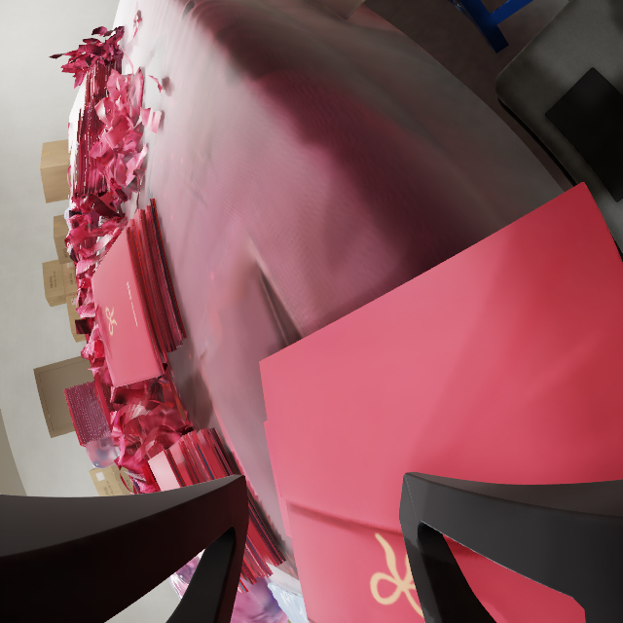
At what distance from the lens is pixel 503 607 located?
4.0 centimetres

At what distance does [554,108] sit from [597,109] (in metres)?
0.083

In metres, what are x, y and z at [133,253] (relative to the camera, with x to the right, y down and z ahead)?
(-0.161, -0.052, 0.249)

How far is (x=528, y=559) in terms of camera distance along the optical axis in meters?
0.022

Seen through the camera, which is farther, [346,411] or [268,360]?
[268,360]

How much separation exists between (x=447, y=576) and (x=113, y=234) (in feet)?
1.807

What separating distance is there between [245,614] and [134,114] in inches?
26.19

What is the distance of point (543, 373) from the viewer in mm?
46

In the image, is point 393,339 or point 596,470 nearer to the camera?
point 596,470

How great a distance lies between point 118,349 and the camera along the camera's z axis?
11.57 inches

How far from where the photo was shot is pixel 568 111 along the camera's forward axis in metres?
0.330

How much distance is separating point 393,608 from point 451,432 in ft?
0.227

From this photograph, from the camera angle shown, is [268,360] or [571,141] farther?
[571,141]

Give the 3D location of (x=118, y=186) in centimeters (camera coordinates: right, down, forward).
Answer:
(-29.5, -19.1, 39.0)

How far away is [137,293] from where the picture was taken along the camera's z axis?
0.804 feet

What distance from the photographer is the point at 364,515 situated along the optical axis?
0.081m

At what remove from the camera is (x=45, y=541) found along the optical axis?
12 millimetres
